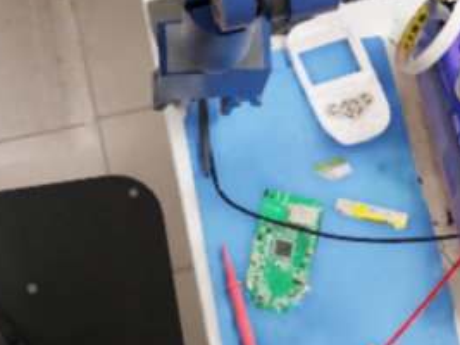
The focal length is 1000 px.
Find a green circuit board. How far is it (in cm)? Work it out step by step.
Pixel: (279, 266)
Endpoints: (248, 263), (309, 277)
Apparent size = √((309 − 248)² + (277 − 263)²) = 63 px
Real size ≈ 5.5 cm
Depth = focal length × real size / apparent size = 1000 × 5.5 / 63 = 87.3 cm
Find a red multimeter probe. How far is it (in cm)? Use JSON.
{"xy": [245, 330], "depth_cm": 84.5}
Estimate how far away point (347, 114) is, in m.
0.914
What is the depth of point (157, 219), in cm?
135.9
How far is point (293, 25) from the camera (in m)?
0.952
